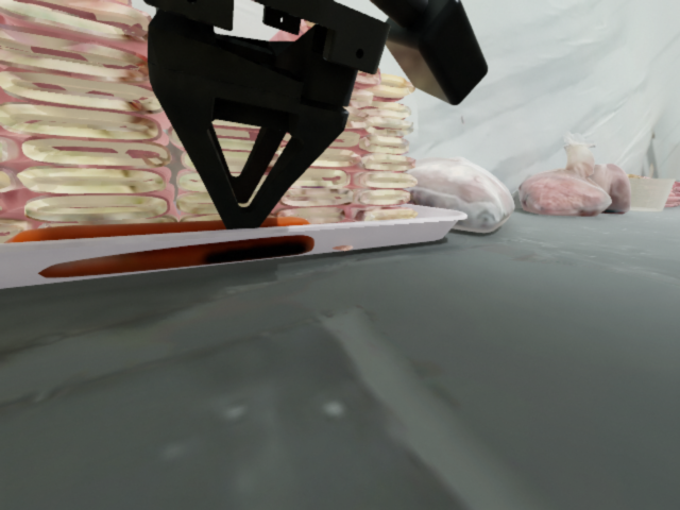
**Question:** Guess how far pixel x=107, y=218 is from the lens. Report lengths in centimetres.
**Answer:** 14.8

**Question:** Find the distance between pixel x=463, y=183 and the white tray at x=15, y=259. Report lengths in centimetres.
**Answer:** 31.7

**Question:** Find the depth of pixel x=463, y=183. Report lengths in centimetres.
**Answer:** 28.7

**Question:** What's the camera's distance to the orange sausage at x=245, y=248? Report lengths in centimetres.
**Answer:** 15.7

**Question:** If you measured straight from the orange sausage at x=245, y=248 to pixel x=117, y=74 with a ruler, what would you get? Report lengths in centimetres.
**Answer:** 9.6

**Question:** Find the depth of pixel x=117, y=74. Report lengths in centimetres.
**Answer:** 12.9

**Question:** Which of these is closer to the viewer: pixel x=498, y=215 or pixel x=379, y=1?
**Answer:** pixel x=379, y=1

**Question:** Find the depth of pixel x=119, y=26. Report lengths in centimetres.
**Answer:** 12.6

